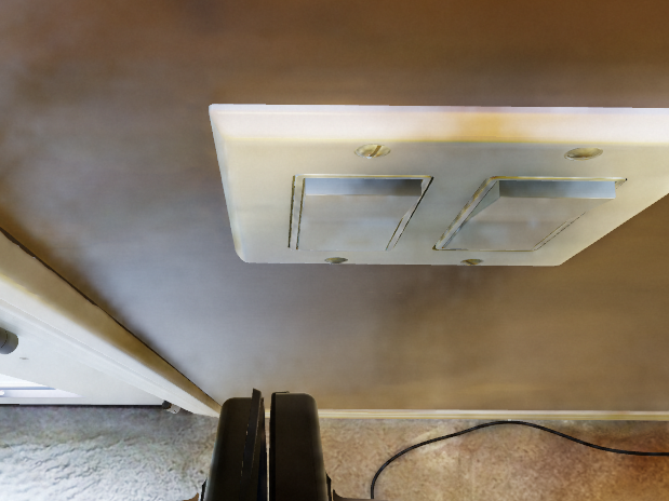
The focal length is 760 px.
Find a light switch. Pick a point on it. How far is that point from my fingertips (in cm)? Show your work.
Where the fingertips would meet: at (268, 455), depth: about 12.0 cm
Light switch: at (340, 225), depth: about 21.6 cm
Ahead = object depth - fingertip depth = 21.6 - 12.0 = 9.6 cm
Right of the fingertips: about 2.0 cm
Down from the fingertips: about -4.1 cm
Total distance = sqrt(ahead^2 + right^2 + down^2) = sqrt(9.6^2 + 2.0^2 + (-4.1)^2) = 10.6 cm
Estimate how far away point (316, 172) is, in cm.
17.8
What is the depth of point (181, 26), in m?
0.129
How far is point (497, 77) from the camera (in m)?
0.146
